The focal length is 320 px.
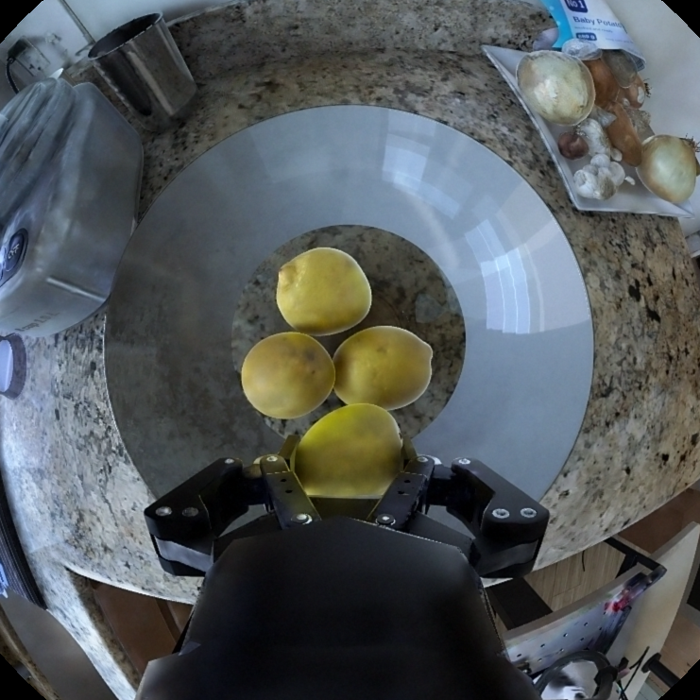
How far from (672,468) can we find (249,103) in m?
0.670

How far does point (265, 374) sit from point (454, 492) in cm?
12.0

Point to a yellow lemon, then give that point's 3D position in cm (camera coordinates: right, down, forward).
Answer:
[372, 367], at (1.3, 1.0, 18.8)

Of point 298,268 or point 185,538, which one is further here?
point 298,268

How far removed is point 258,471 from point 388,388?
0.090 metres

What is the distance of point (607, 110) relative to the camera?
0.720 feet

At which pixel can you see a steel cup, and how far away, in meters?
(153,70), 0.195 meters

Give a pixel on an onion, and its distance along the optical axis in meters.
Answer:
(572,93), 0.189 meters

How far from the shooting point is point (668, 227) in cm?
25.9

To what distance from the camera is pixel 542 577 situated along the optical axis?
1052 mm

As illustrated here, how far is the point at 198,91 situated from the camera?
279 millimetres

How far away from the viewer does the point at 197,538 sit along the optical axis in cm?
8.7

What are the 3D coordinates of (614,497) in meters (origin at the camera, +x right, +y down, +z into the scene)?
(0.280, 0.157, 0.233)

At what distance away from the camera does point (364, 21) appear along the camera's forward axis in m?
0.242

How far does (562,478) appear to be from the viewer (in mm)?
238

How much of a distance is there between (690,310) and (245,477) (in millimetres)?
519

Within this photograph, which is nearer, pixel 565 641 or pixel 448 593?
pixel 448 593

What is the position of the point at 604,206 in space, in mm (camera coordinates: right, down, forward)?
(261, -147, 234)

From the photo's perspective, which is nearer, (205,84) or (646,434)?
(646,434)

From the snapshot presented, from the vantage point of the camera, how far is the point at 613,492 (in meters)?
0.233
